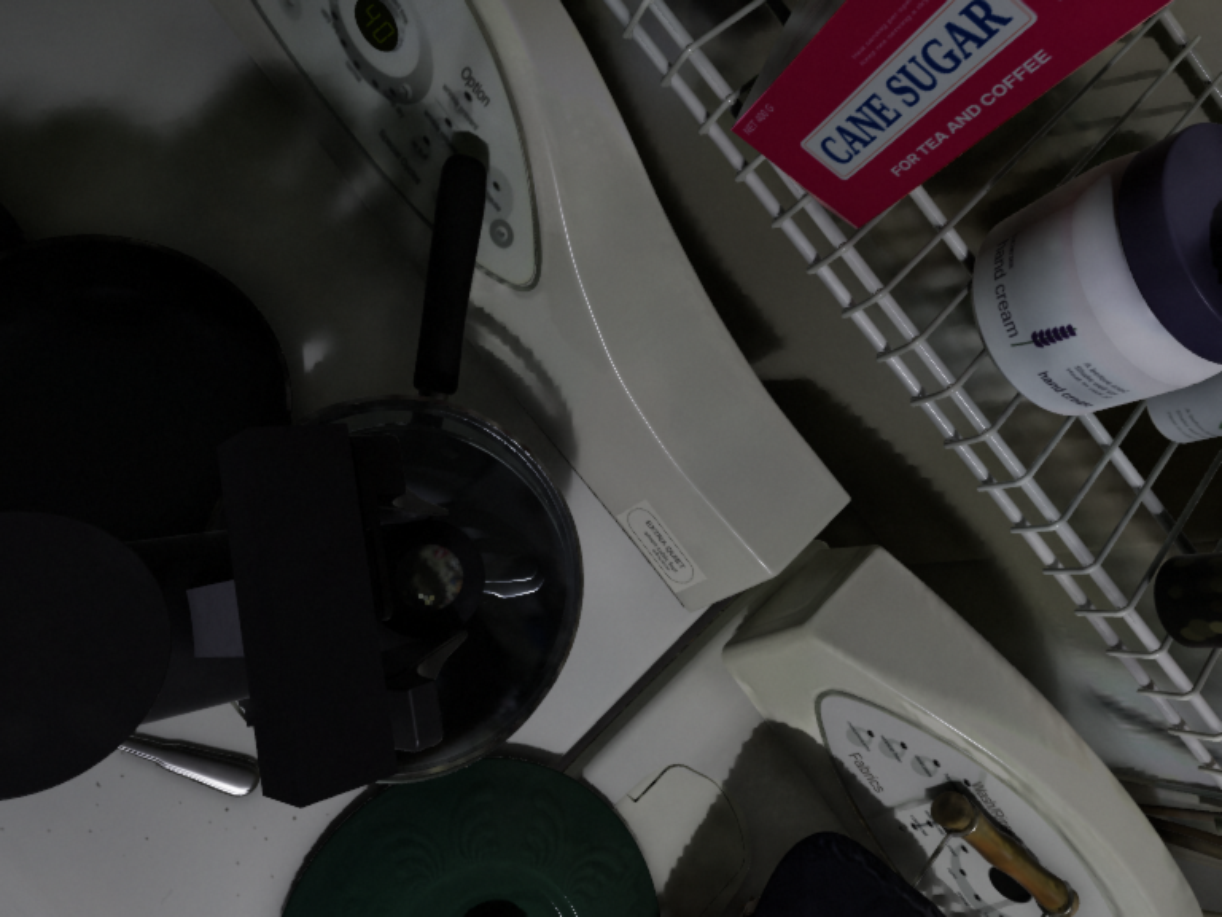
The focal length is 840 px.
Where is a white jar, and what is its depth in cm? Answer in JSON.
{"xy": [1070, 360], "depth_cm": 32.9}
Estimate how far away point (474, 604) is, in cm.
38.7
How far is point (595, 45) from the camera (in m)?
0.839
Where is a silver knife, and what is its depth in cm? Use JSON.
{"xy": [225, 771], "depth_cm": 49.5}
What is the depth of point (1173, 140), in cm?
29.6
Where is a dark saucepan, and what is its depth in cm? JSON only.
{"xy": [462, 247], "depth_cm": 47.2}
